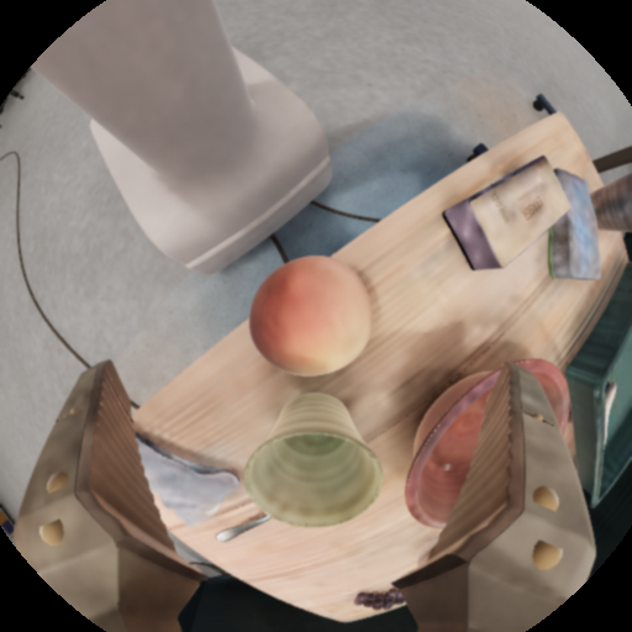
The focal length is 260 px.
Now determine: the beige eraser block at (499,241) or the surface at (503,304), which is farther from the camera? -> the surface at (503,304)
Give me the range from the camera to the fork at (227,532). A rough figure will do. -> 22 centimetres
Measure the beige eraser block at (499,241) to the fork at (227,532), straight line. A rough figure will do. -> 40 centimetres
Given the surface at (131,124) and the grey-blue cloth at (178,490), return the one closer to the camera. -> the surface at (131,124)
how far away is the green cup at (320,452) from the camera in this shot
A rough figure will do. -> 21 centimetres
